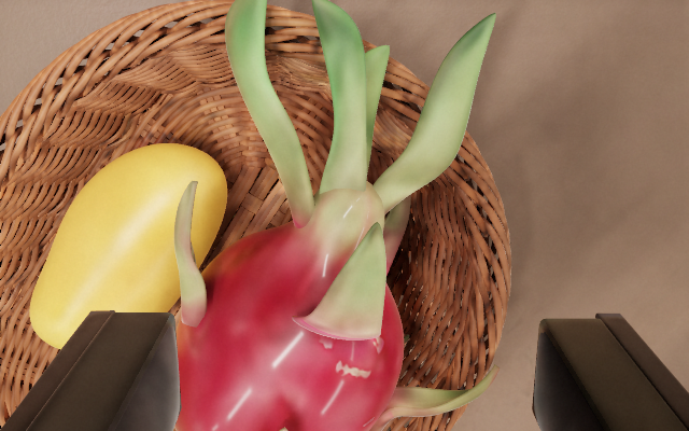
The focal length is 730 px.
Distance, the spot at (335, 294) to the pink dragon fruit at pixel (321, 294)?
(A) 2.7 centimetres
(B) 1.4 centimetres
(C) 4.9 centimetres
Answer: (A) 2.7 centimetres
Distance, the spot at (535, 67) to the spot at (142, 157)?
(A) 10.1 centimetres
(B) 71.0 centimetres
(C) 37.0 centimetres
(D) 19.3 centimetres
Answer: (D) 19.3 centimetres
Distance, the spot at (214, 73) to the spot at (53, 124)?
(A) 1.8 centimetres
(B) 3.7 centimetres
(C) 7.3 centimetres
Answer: (C) 7.3 centimetres
Distance, the spot at (238, 302) to the spot at (425, 401)?
(A) 4.8 centimetres
(B) 9.6 centimetres
(C) 6.8 centimetres
Answer: (B) 9.6 centimetres
I'd like the distance from the camera to the pink dragon fruit at pixel (321, 294).
(A) 28.4 centimetres
(B) 43.4 centimetres
Answer: (A) 28.4 centimetres
Where along the depth axis is the spot at (142, 157), counting from the camera?
(A) 32.2 centimetres
(B) 18.2 centimetres
(C) 56.8 centimetres
Answer: (A) 32.2 centimetres
If I'm looking through this camera, how far away is the spot at (535, 67)?
(A) 36.1 centimetres
(B) 17.4 centimetres
Answer: (A) 36.1 centimetres
